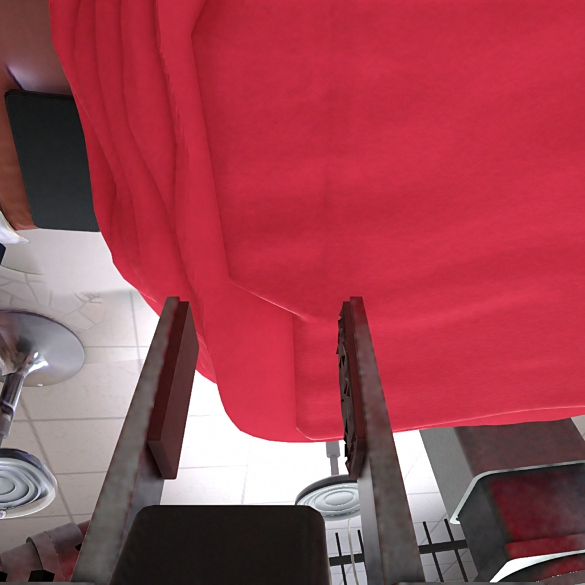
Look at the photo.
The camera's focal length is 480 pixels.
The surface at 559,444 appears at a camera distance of 21.0 inches.
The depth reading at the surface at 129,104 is 6.4 inches.
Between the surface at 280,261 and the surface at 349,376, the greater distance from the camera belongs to the surface at 280,261.
